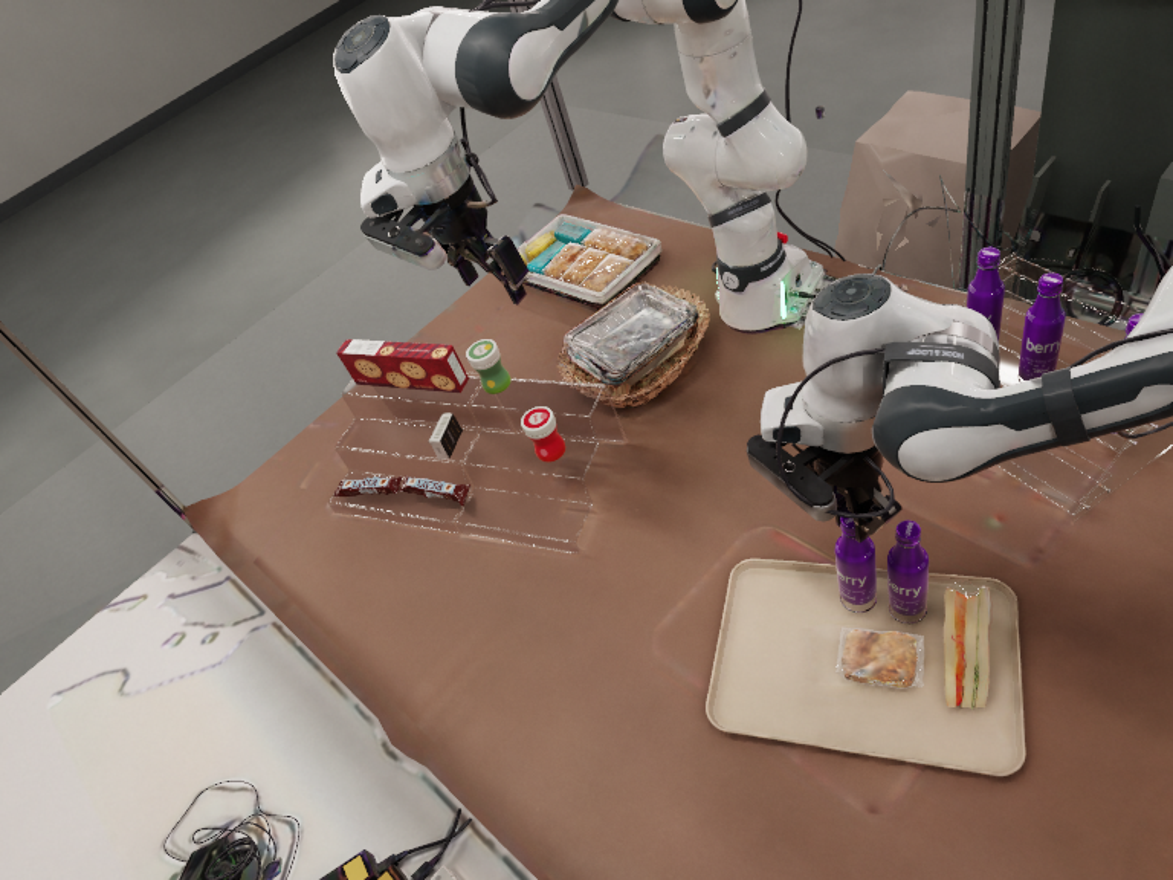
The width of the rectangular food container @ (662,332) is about 0.23 m.
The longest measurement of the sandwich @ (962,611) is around 0.15 m.
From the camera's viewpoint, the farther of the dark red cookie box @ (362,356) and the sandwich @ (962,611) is the dark red cookie box.
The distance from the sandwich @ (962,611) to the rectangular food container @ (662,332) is 0.77 m.
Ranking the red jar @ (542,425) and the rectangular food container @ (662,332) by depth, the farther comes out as the rectangular food container.
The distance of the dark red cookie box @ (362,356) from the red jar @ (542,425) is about 0.39 m.
